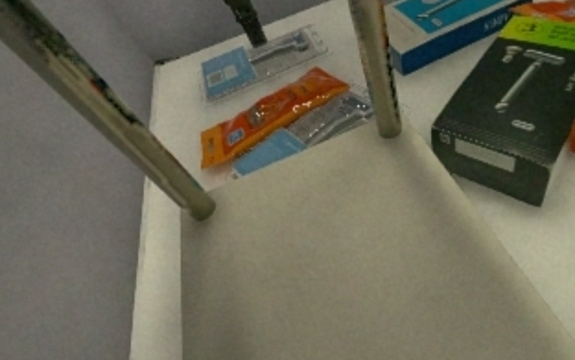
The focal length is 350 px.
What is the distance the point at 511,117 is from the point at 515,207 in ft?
0.25

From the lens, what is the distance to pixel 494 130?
246mm

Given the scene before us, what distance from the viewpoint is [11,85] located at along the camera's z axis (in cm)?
34.8

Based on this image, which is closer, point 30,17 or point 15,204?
point 30,17

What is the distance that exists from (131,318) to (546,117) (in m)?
0.40

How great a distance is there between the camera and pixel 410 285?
0.20 meters

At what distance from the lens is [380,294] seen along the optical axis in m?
0.20

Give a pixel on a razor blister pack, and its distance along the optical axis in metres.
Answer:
(247, 74), 0.495 metres

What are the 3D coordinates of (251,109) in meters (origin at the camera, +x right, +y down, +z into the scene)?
(-0.031, -0.086, 0.431)

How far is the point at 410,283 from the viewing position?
0.657 ft

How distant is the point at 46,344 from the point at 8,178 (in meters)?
0.12

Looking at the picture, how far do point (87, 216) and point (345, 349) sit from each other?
274 millimetres

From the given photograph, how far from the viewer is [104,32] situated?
0.55m

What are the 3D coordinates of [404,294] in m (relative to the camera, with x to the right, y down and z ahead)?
(0.072, 0.065, 0.198)

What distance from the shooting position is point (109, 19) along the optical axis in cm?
58.8

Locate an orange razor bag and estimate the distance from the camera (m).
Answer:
(299, 102), 0.398 m

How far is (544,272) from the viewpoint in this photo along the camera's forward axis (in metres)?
0.23

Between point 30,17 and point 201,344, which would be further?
point 201,344
